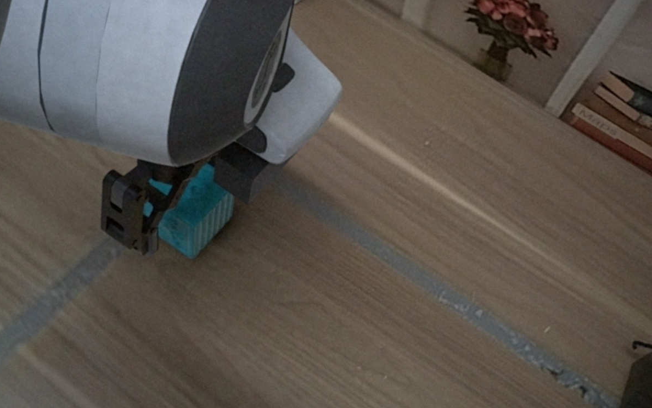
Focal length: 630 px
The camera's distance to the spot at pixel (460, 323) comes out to 0.537 metres.
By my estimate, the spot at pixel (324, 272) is 0.538 metres from the camera.
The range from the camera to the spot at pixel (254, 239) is 0.542 metres.
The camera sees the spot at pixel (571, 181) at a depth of 0.650 metres.
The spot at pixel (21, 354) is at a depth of 0.455 metres.
